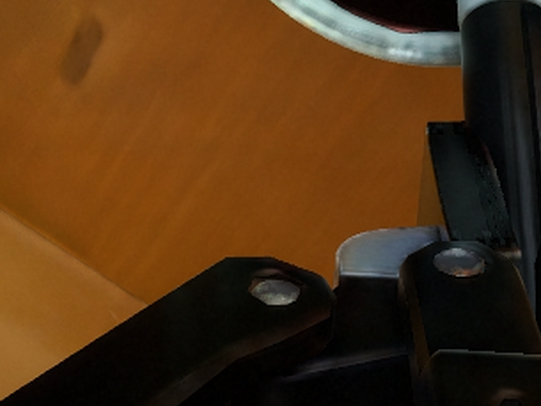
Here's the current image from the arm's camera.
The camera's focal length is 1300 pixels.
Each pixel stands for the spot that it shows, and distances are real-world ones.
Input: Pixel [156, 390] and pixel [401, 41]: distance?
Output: 9.9 centimeters
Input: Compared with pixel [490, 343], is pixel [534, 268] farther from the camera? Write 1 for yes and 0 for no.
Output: 1
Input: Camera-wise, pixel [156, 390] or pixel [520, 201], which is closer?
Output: pixel [156, 390]
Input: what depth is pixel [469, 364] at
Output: 10.3 centimeters
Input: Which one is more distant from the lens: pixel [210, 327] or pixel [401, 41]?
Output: pixel [401, 41]
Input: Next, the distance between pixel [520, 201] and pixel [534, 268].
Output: 0.9 centimeters
